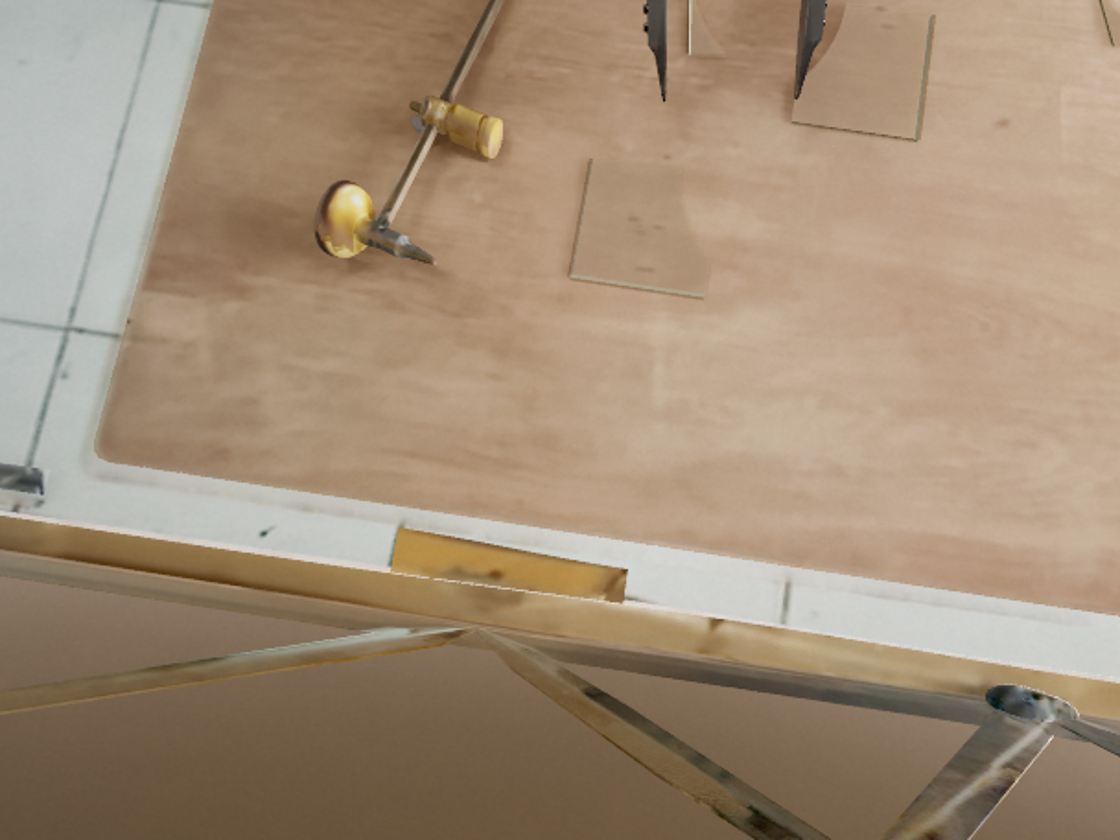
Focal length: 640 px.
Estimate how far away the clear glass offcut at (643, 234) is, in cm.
53.3
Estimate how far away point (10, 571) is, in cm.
34.1
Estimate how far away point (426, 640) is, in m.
0.328
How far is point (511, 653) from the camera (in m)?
0.328
